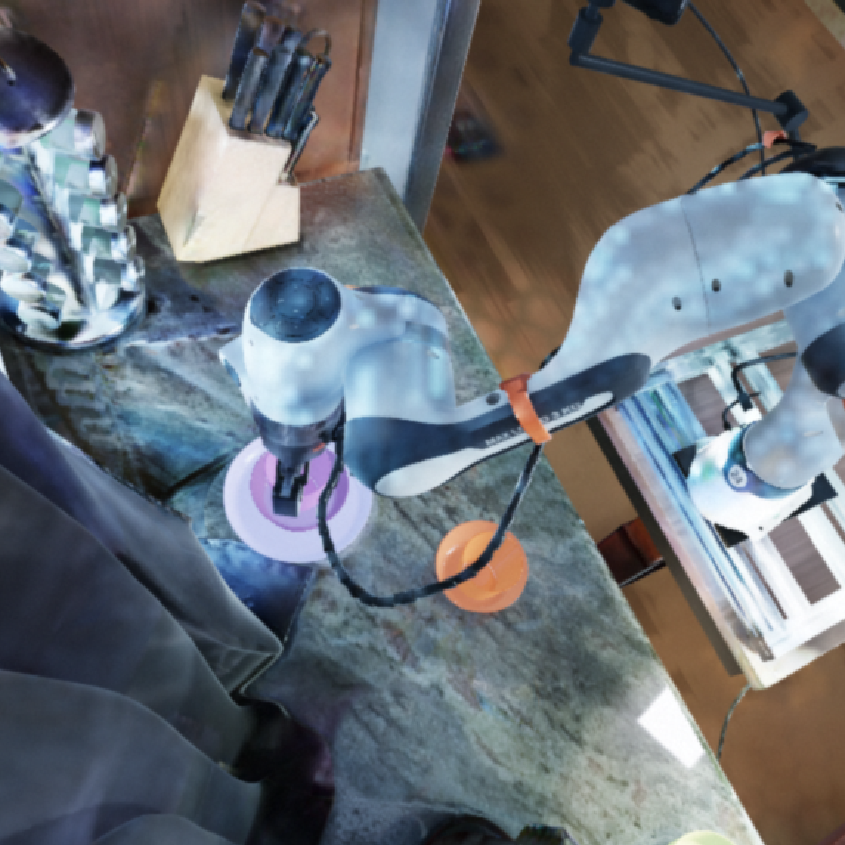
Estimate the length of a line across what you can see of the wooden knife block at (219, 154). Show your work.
Physical size ≈ 23.1 cm
Endpoints: (202, 77), (241, 252)
Size in the image = √((241 − 202)² + (252 − 77)²) = 179 px
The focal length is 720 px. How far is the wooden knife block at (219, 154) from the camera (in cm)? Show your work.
Distance from the camera = focal length × physical size / size in the image = 720 × 23.1 / 179 = 92.9 cm
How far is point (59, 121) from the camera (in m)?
0.693
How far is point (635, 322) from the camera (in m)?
0.535
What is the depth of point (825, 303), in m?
0.571
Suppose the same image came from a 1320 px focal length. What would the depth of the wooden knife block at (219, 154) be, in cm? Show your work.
Distance from the camera = focal length × physical size / size in the image = 1320 × 23.1 / 179 = 170.3 cm
